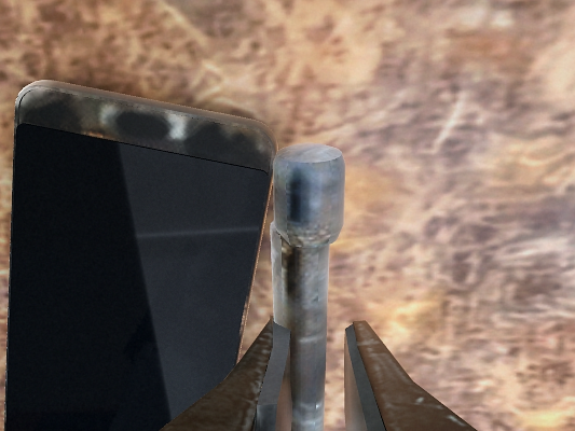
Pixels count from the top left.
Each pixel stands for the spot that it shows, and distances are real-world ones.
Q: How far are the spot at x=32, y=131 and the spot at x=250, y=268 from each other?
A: roughly 70 mm
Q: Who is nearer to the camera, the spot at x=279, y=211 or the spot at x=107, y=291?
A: the spot at x=279, y=211
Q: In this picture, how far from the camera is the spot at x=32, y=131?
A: roughly 181 mm
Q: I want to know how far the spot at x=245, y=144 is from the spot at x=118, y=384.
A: roughly 87 mm
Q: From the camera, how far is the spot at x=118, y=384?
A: roughly 210 mm
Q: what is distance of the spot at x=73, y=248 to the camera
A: roughly 193 mm
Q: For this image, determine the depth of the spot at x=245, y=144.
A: roughly 180 mm
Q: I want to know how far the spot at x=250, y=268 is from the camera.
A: roughly 192 mm
